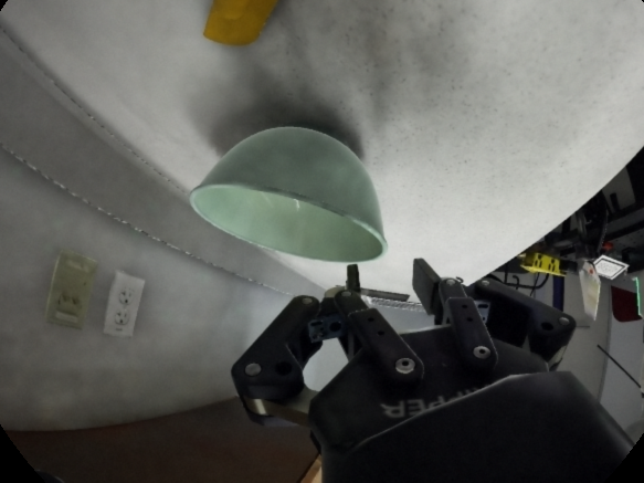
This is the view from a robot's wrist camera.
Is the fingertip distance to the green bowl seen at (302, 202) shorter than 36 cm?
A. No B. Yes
B

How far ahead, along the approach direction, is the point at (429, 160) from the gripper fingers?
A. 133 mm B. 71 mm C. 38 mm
B

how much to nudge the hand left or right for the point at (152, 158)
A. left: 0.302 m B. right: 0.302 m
A

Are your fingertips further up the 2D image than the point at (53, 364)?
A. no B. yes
B

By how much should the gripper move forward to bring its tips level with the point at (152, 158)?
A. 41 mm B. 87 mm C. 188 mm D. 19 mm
C

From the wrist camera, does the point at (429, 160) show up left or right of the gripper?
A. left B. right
B

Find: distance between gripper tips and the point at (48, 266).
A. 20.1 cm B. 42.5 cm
B

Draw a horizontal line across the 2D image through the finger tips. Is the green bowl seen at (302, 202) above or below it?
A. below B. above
B

